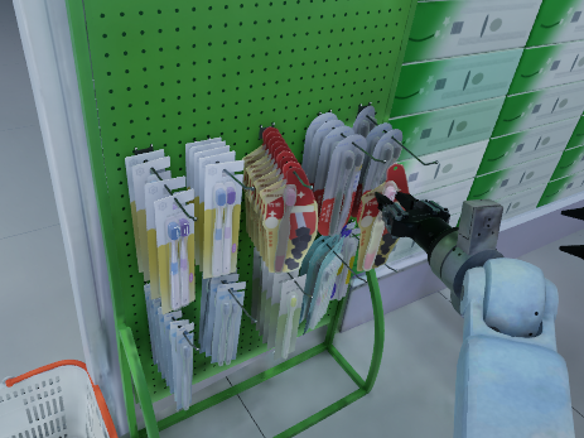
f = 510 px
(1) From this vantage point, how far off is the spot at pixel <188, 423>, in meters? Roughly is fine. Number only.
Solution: 1.3
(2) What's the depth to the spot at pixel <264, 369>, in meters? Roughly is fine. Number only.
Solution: 1.4
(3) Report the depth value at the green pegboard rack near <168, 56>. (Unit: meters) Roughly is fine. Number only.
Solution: 0.7
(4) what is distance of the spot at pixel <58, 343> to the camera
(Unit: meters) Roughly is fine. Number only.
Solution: 1.4
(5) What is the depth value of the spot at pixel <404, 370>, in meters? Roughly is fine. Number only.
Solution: 1.5
